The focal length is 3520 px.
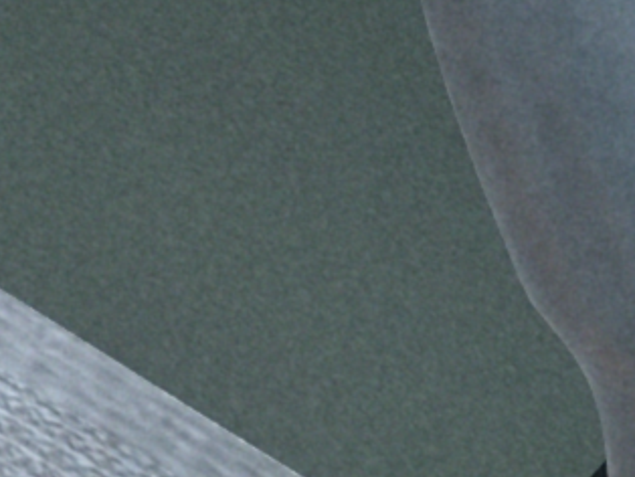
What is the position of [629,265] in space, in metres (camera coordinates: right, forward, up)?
(0.049, 0.556, -0.004)

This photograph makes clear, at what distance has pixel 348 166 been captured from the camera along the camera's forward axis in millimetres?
2362

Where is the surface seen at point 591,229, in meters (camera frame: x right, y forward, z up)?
(0.043, 0.557, 0.001)

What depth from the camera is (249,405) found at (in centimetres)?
211.4

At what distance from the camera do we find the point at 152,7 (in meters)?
2.36

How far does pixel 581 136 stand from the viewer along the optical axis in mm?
550

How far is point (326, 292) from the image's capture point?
2.24m

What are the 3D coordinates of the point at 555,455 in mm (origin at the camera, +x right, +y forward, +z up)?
(152, 2258, -139)

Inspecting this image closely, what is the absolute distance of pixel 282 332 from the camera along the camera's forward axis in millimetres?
2185

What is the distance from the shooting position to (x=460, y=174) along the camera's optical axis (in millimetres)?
2434

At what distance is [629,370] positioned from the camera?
571 millimetres

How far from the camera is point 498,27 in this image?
55.3 centimetres
